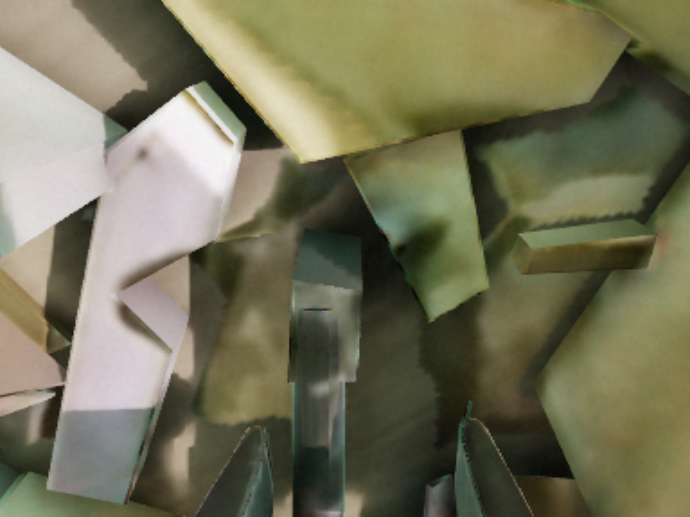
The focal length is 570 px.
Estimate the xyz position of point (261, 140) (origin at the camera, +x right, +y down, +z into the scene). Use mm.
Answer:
(-17, -24, 118)

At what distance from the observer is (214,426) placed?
0.467 ft

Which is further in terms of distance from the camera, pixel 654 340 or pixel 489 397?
pixel 489 397

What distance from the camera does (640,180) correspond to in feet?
0.391

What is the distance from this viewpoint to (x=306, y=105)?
9.4cm

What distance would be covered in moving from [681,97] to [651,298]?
1.67 inches

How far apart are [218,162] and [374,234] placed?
0.125 ft

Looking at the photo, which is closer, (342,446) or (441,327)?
(342,446)

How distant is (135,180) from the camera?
105 mm

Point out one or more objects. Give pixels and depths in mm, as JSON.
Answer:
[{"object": "wood chip", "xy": [444, 257], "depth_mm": 114}, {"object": "pale wooden strip", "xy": [132, 365], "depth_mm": 119}]

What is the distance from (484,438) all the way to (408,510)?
0.061 metres

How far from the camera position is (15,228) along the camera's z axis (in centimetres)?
7.5

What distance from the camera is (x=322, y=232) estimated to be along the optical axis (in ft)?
0.404

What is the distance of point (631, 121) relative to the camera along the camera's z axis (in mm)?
115

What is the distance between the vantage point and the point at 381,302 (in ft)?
0.427

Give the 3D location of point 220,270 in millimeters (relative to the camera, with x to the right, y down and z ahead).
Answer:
(-27, 3, 128)

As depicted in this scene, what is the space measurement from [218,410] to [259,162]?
62 mm

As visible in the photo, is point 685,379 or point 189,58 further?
point 189,58
